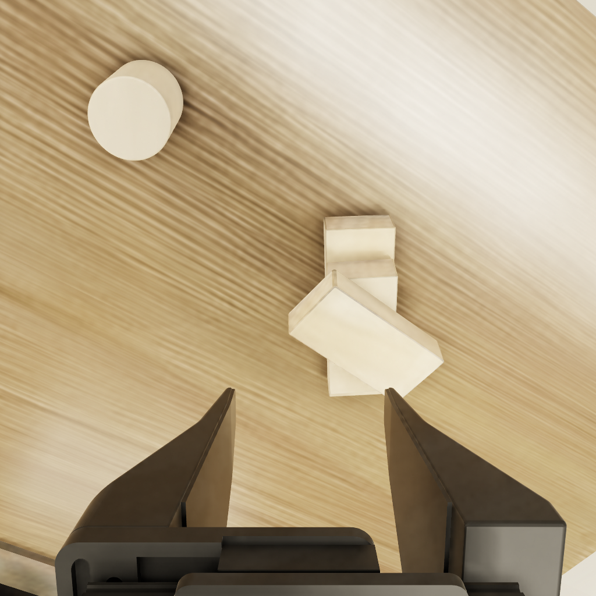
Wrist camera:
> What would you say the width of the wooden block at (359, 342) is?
1.3 in.
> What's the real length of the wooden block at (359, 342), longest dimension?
2.5 in.
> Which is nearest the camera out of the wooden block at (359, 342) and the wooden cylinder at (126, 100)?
The wooden cylinder.
